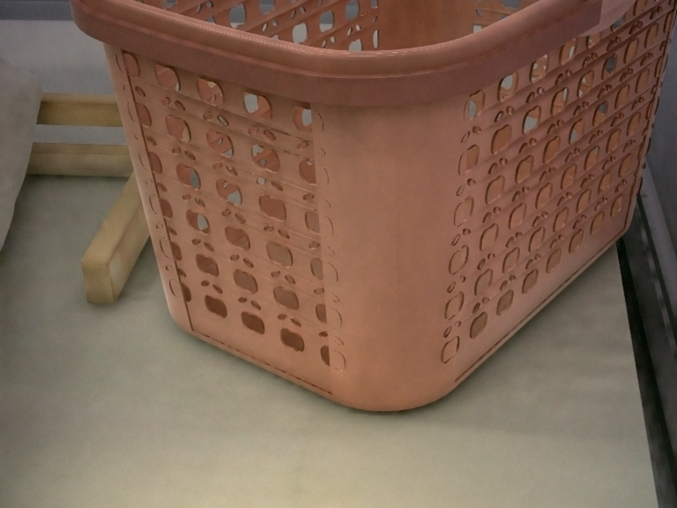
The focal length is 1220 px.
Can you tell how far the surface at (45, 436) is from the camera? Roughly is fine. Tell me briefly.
The depth is 52 cm.

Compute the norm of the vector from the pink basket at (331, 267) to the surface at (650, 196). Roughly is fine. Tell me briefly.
Roughly 35 cm.

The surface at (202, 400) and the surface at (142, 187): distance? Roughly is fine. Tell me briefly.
Around 10 cm.

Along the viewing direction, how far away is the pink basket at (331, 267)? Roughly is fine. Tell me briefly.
48 cm.

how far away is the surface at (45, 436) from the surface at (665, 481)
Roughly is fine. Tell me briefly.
It's about 26 cm.

